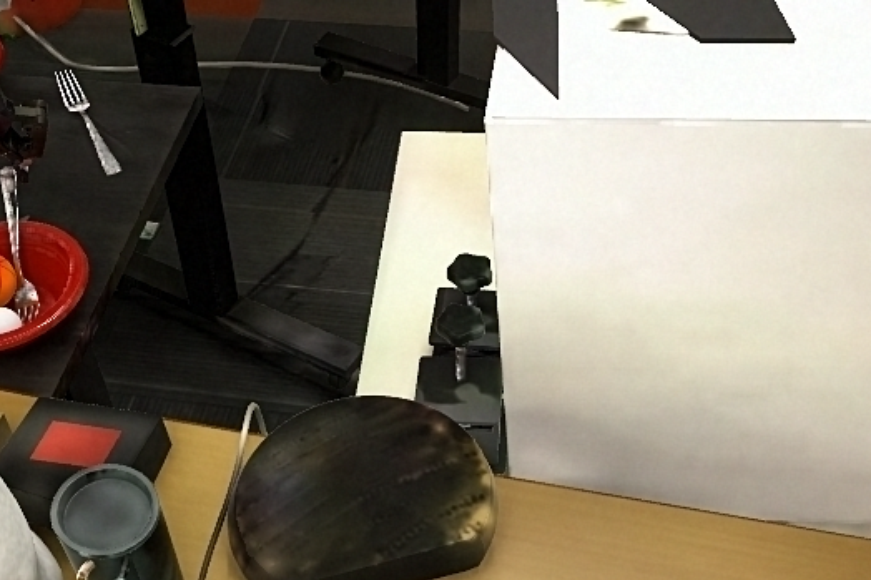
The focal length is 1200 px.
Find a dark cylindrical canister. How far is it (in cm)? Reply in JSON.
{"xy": [138, 569], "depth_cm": 83.0}
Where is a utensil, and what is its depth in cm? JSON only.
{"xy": [10, 200], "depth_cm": 120.1}
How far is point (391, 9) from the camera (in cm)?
284.7
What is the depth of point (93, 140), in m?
1.360
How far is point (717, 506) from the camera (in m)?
1.075
